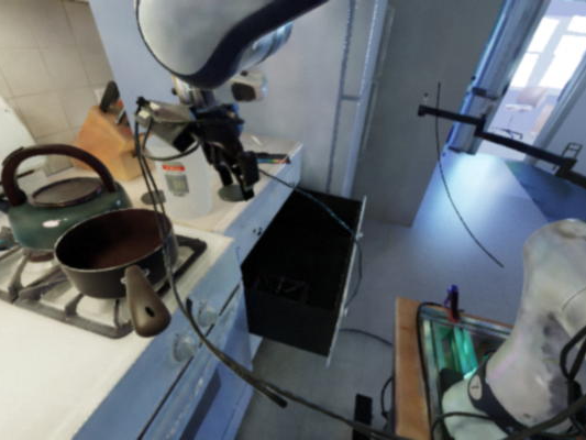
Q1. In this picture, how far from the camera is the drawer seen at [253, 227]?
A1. 929 mm

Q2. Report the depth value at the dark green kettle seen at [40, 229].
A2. 547 mm

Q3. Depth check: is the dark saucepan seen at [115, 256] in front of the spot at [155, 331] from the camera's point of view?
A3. no

